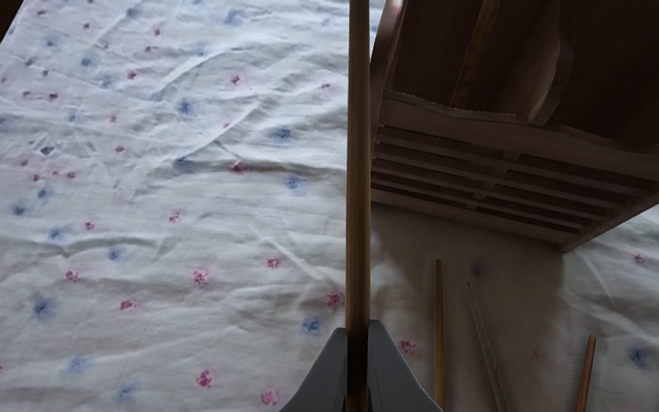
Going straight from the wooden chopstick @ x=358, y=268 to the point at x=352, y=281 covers 4 millimeters.
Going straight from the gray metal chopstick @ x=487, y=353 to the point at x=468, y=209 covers 85 millimeters.
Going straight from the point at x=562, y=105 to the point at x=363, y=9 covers 206 millimeters.
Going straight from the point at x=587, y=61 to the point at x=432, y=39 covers 78 millimeters.
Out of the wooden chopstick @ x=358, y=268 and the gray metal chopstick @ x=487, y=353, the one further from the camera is the gray metal chopstick.
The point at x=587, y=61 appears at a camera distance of 212 millimeters.
